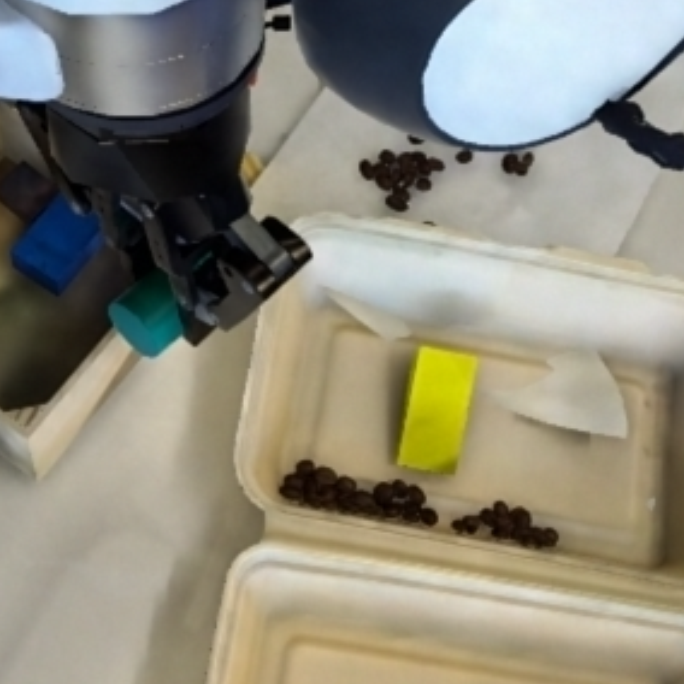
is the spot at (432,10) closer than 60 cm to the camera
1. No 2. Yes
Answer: 2
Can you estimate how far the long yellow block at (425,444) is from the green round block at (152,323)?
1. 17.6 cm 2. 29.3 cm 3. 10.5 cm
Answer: 1
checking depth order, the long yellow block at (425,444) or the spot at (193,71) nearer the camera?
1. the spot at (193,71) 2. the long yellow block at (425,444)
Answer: 1
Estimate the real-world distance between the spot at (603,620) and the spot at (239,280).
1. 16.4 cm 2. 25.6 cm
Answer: 2
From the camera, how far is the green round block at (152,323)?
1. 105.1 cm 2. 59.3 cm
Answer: 2
